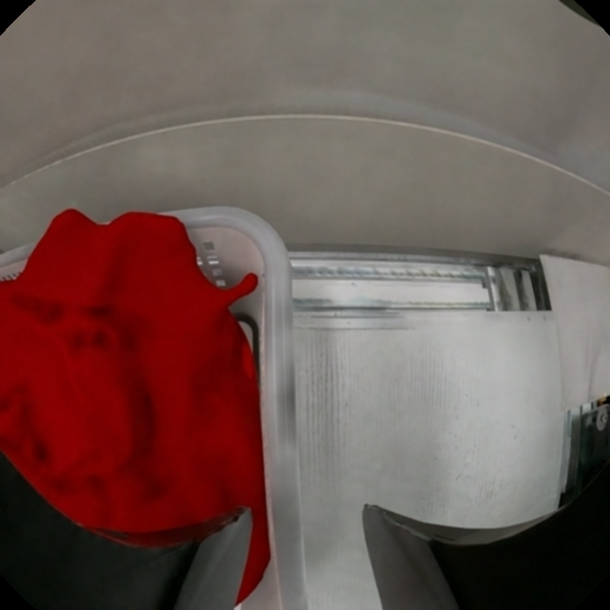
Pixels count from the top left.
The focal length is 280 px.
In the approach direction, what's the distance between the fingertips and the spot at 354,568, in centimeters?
approximately 4.9 cm
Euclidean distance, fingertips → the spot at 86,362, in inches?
approximately 5.0 in
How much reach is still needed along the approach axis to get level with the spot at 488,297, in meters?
approximately 0.178 m
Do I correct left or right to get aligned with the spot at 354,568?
right
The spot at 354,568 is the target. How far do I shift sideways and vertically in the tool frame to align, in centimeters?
right by 4.3 cm, down by 17.0 cm
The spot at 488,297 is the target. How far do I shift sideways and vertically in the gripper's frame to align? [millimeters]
right by 196 mm, up by 55 mm
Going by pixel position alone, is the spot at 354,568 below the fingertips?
yes
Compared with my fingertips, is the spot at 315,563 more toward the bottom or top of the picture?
bottom
